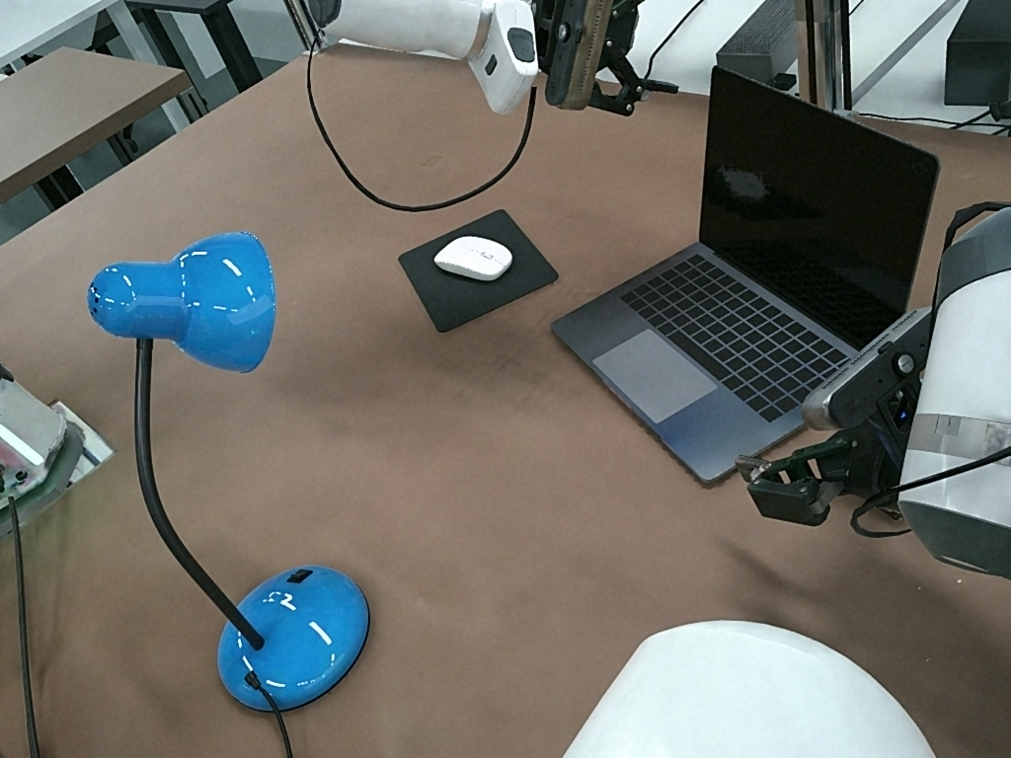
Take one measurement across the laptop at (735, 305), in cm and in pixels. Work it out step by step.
True size ≈ 33.4 cm
Edges: (655, 433), (852, 120)
Apparent size = √((852 − 655)² + (433 − 120)²) = 370 px
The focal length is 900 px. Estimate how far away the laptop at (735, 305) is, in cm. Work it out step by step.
Depth = focal length × true size / apparent size = 900 × 33.4 / 370 = 81.2 cm
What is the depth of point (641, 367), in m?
0.939
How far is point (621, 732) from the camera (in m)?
0.249
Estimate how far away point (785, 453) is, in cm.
82.1
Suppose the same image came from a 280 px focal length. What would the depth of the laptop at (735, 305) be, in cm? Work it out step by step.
Depth = focal length × true size / apparent size = 280 × 33.4 / 370 = 25.3 cm
